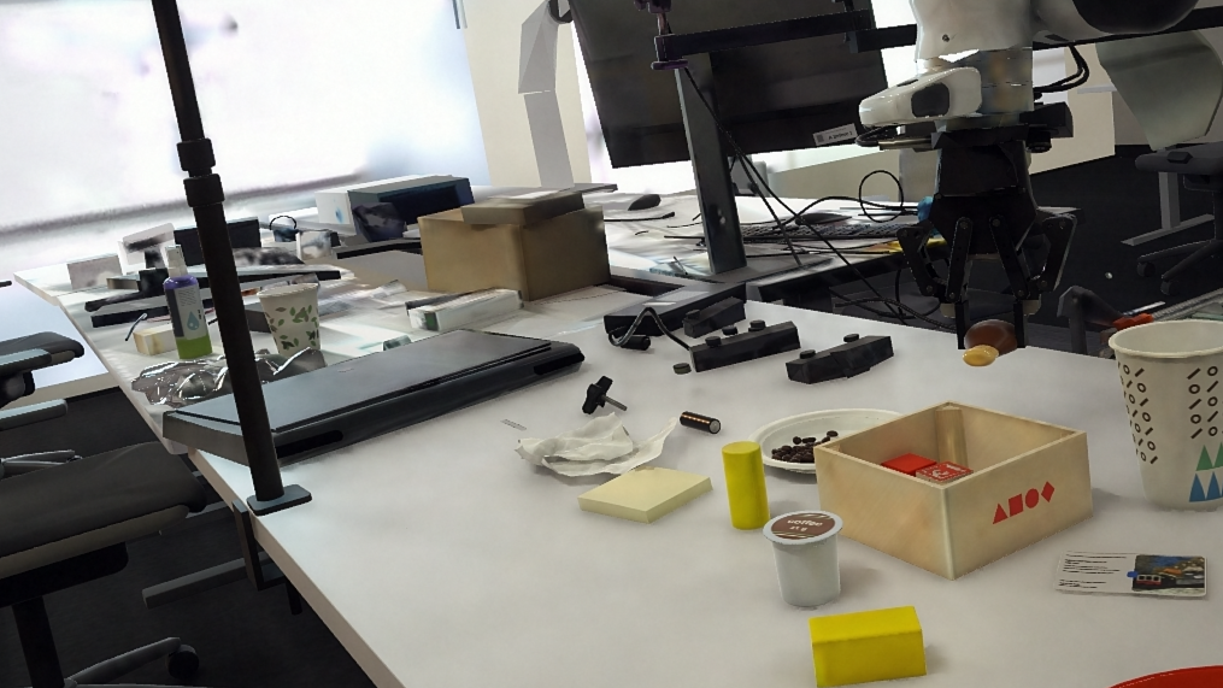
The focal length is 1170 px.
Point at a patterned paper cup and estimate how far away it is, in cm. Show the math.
Position in the image: (1171, 401)
Edge pixels: (1170, 508), (1180, 320)
Apparent size = √((1180 - 1170)² + (508 - 320)²) = 188 px
True size ≈ 13.4 cm
Depth = focal length · true size / apparent size = 1170 · 13.4 / 188 = 83.4 cm
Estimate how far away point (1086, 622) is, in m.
0.664
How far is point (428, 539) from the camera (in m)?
0.931
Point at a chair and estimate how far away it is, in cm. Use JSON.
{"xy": [124, 493], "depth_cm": 205.7}
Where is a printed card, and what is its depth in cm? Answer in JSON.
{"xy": [1145, 576], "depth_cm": 70.3}
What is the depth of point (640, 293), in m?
1.942
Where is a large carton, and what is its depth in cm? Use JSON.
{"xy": [570, 266], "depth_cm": 196.6}
